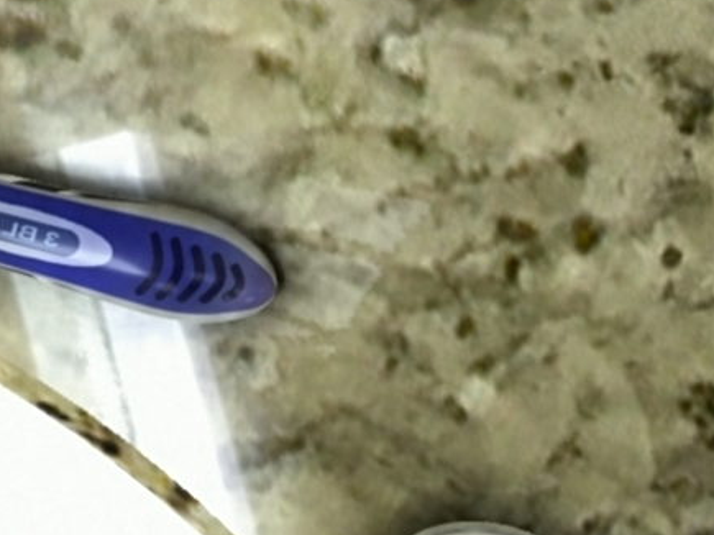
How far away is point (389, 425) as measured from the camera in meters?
0.196

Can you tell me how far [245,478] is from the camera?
199 mm

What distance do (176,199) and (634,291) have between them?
0.076 m

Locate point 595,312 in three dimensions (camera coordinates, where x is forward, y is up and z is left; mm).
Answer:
(190, -8, -39)

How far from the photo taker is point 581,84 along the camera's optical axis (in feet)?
0.612

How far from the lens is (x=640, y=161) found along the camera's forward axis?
0.187 metres

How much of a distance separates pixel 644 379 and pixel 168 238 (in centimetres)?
8.0

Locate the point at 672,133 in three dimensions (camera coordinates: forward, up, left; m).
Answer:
(0.186, 0.022, -0.052)

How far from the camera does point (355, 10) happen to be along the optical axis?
0.189 metres

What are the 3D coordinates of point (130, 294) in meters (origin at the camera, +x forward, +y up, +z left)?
(0.187, -0.004, 0.034)

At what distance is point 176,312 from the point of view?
18.9cm

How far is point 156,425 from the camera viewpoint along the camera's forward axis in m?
0.200

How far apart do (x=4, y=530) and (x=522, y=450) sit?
18.5 centimetres

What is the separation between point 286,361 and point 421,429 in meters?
0.025

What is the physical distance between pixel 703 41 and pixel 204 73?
8.2cm

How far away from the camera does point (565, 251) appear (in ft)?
0.622

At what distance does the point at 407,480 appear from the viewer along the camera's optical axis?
197 millimetres
